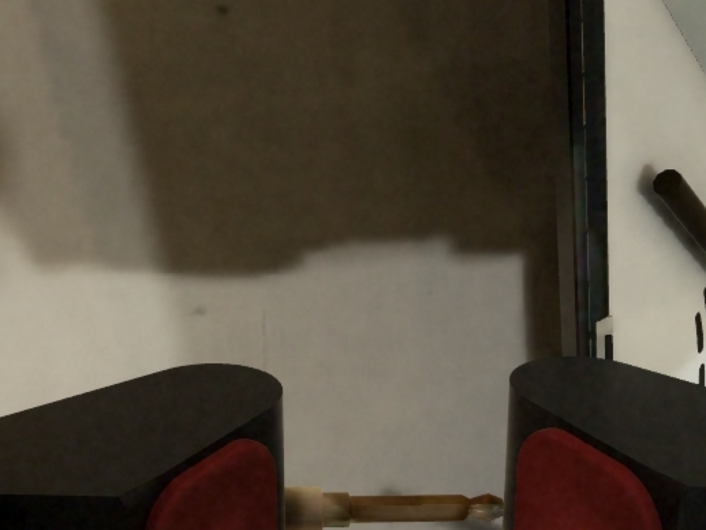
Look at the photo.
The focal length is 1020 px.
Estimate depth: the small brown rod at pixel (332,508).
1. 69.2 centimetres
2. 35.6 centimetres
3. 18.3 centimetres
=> 3
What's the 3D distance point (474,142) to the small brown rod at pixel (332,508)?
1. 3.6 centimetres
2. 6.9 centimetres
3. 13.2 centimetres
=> 3
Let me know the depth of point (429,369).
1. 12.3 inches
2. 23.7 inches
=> 1
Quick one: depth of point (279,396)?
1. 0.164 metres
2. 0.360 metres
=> 1
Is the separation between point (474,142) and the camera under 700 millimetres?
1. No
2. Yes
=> 2
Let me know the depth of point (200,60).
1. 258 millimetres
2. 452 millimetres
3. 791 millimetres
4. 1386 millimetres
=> 1
